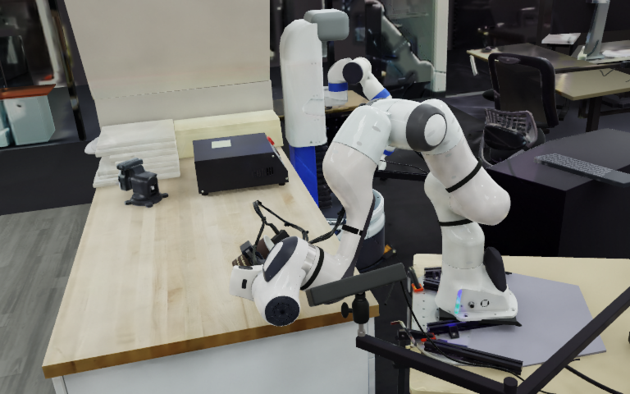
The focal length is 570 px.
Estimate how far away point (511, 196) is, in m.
2.55
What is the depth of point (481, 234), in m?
1.52
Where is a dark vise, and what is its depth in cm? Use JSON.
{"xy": [129, 181], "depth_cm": 219.1}
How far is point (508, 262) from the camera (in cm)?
187.8
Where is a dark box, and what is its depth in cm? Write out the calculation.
Pixel: (218, 158)
Opposite edges: (195, 168), (281, 157)
Apparent span = sqrt((281 - 195)^2 + (168 - 157)^2) = 87 px
True span ≈ 33.3 cm
Distance = focal length * true span / apparent span = 570 * 33.3 / 87 = 218.2 cm
